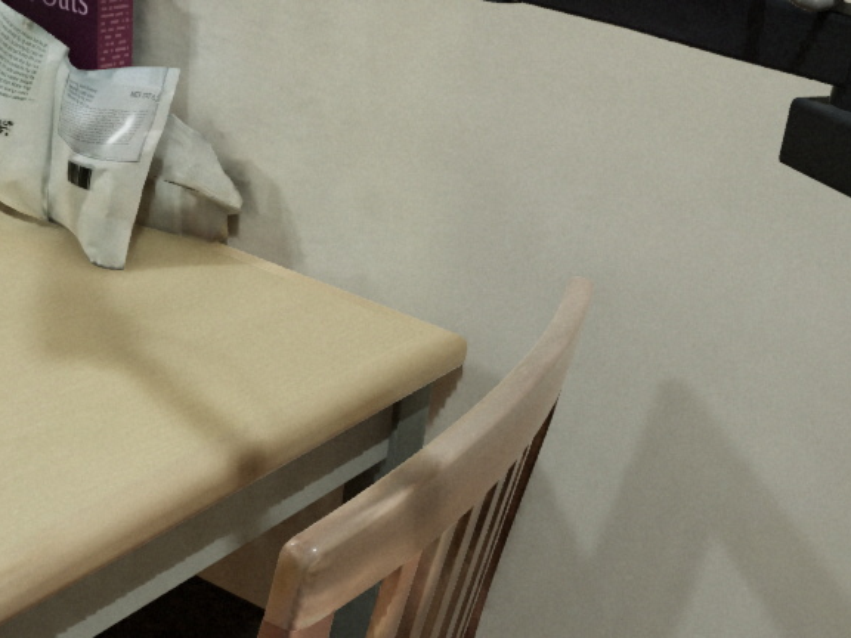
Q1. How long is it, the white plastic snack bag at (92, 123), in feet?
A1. 0.5 ft

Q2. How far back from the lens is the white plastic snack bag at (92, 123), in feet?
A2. 3.9 ft

